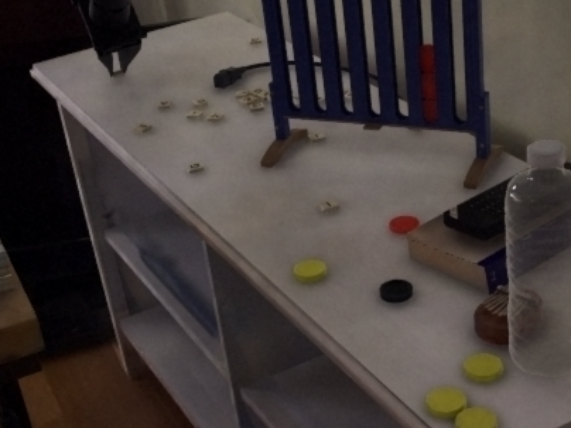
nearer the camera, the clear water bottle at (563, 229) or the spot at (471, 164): the clear water bottle at (563, 229)
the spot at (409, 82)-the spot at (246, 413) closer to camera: the spot at (409, 82)
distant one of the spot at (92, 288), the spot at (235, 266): the spot at (92, 288)
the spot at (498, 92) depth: 1.4 meters
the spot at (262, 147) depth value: 1.4 meters
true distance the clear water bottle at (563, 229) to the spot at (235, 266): 0.4 meters
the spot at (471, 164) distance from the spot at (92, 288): 1.2 meters
